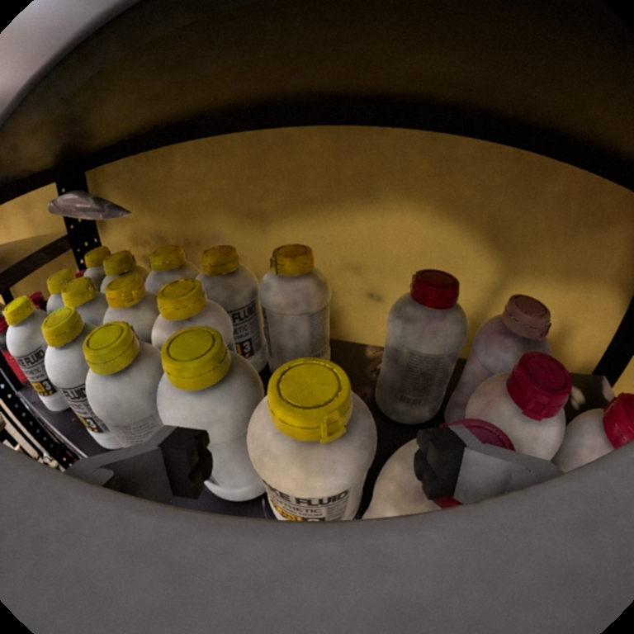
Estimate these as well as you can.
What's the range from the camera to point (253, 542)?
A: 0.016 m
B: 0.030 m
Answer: B
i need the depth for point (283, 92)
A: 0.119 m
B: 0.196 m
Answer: B
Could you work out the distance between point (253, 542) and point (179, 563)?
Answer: 0.010 m
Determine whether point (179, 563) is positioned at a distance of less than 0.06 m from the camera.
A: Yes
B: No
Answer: A
